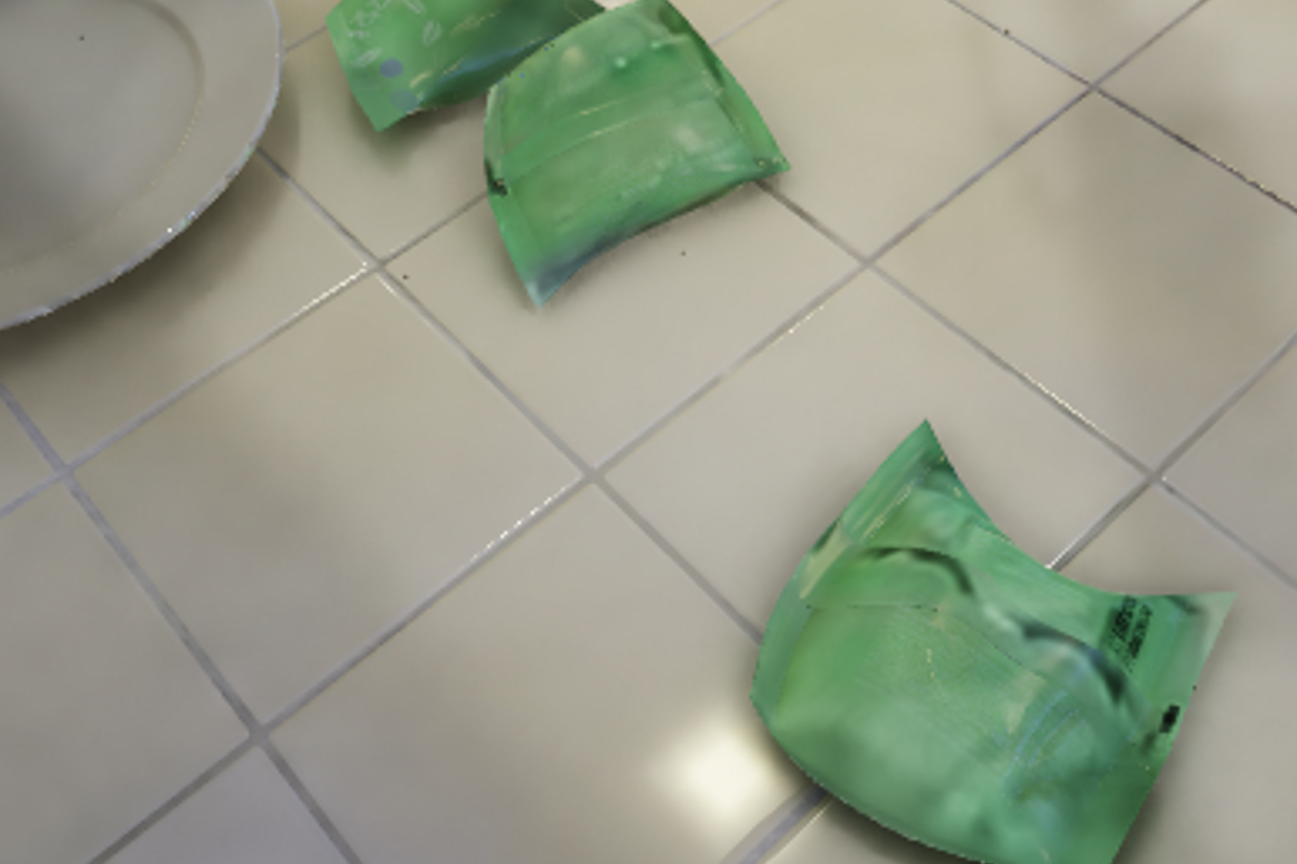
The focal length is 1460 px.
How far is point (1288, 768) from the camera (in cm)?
35.7
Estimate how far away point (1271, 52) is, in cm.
51.0
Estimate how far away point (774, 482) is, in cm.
41.4
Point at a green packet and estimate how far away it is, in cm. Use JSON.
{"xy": [912, 704], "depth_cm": 34.6}
